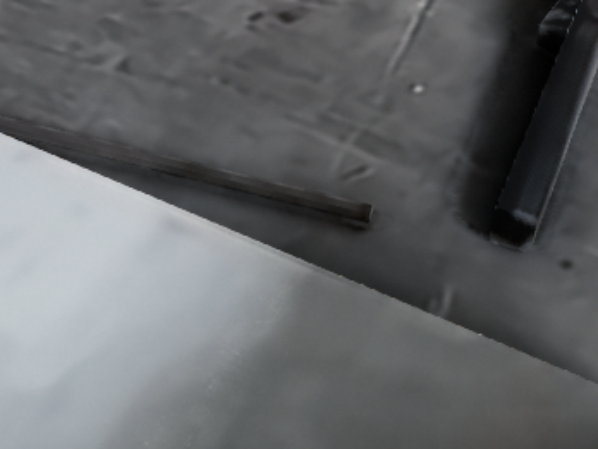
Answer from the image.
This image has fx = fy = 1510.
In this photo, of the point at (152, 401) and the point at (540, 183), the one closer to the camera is the point at (152, 401).
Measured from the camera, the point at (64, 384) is 48 centimeters away.
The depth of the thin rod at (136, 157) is 58 centimeters.
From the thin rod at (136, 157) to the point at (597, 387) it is 20 centimeters.
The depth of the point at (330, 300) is 51 centimeters.
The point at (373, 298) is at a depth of 51 centimeters.
